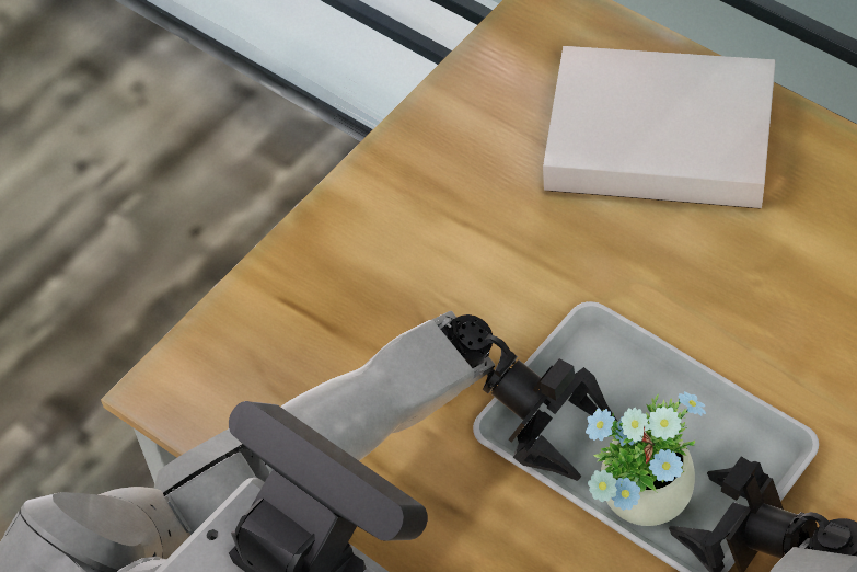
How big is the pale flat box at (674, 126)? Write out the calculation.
Actual span ~ 31.9 cm
Edge pixels: (551, 116), (769, 134)
Apparent span = sqrt((769 - 551)**2 + (134 - 116)**2) = 219 px
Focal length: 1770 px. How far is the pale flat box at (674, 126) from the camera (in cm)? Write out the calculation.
Distance = focal length * actual span / apparent span = 1770 * 31.9 / 219 = 257.8 cm
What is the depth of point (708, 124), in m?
2.587
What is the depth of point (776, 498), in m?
2.178
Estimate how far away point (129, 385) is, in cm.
239.1
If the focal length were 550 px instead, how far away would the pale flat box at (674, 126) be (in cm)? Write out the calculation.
Distance = focal length * actual span / apparent span = 550 * 31.9 / 219 = 80.1 cm
